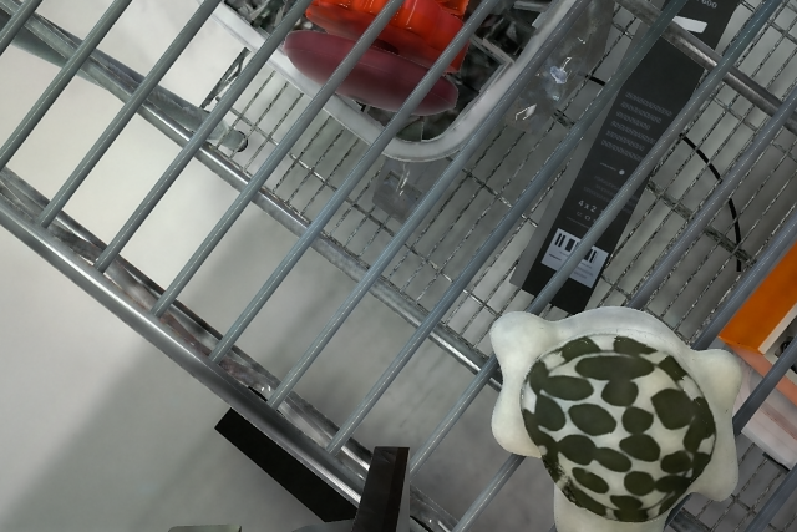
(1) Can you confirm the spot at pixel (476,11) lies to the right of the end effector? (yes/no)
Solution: No
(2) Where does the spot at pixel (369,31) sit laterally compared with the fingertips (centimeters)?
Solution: Left: 5.7 cm
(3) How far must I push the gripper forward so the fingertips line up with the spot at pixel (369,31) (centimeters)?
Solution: 4.0 cm
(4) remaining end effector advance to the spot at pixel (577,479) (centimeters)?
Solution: 0.6 cm
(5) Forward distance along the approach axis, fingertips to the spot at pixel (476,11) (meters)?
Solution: 0.041 m
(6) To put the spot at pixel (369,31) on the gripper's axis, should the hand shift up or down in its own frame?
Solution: Up
